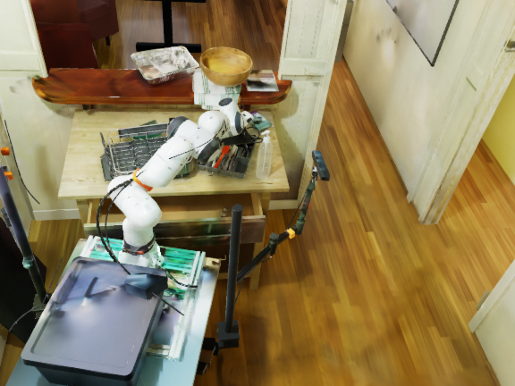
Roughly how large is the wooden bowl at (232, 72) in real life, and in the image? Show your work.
True span ≈ 28.5 cm
Edge pixels: (201, 66), (252, 66)
Apparent span = 252 - 201 = 51 px
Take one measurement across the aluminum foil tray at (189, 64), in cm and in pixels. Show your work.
True span ≈ 30.0 cm
Edge pixels: (139, 69), (193, 58)
Apparent span = √((193 - 139)² + (69 - 58)²) = 55 px
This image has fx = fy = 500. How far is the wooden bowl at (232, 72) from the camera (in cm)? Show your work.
Distance from the camera = focal length · true span / apparent span = 500 · 28.5 / 51 = 279.4 cm
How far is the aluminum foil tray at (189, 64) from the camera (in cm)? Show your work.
Distance from the camera = focal length · true span / apparent span = 500 · 30.0 / 55 = 272.7 cm
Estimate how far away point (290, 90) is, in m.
2.820
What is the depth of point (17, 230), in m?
1.630
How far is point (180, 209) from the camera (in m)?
2.577
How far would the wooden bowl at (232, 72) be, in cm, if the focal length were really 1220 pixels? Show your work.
Distance from the camera = focal length · true span / apparent span = 1220 · 28.5 / 51 = 681.8 cm
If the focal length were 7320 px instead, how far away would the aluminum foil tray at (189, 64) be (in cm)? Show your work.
Distance from the camera = focal length · true span / apparent span = 7320 · 30.0 / 55 = 3992.7 cm
